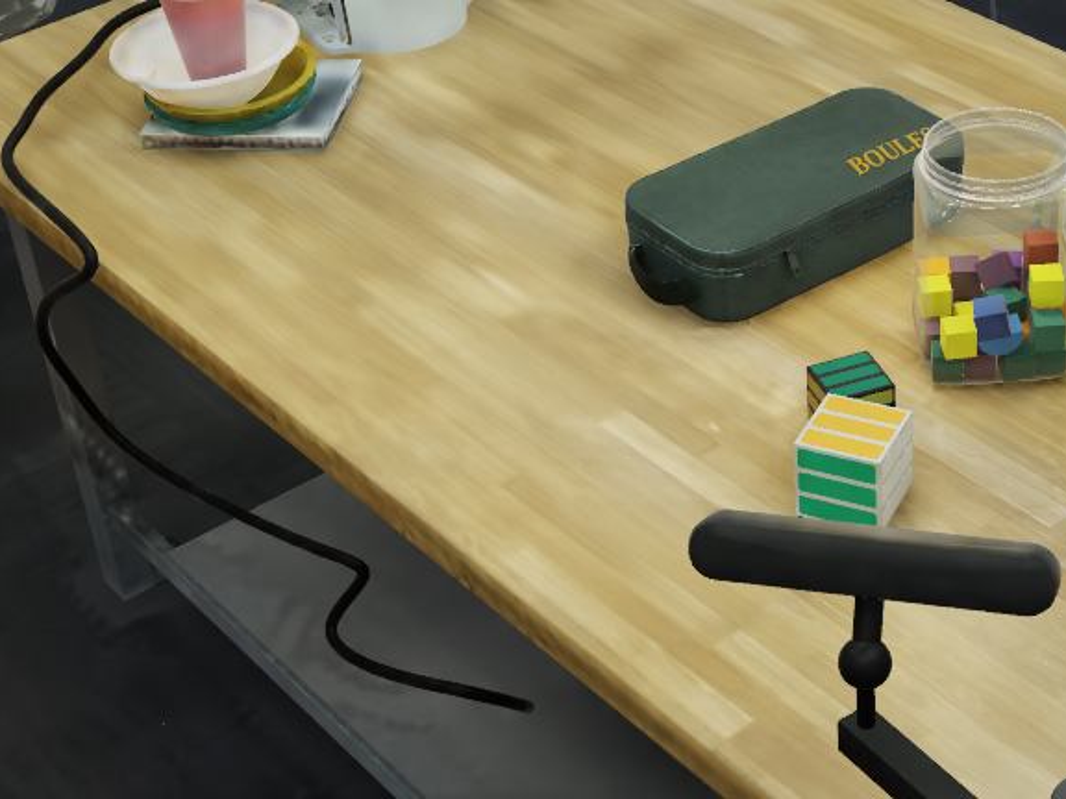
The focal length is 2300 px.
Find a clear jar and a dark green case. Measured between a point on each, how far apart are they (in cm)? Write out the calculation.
Clear jar: at (959, 204), depth ≈ 177.9 cm
Dark green case: at (741, 233), depth ≈ 194.9 cm
Gap across the image ≈ 16.3 cm
Depth gap = 194.9 - 177.9 = 17.0 cm
Total distance = √(gap across the image² + depth gap²) = √(16.3² + 17.0²) = 23.6 cm
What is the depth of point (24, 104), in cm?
238.7
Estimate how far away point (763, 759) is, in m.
1.55
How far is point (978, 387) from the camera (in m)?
1.87
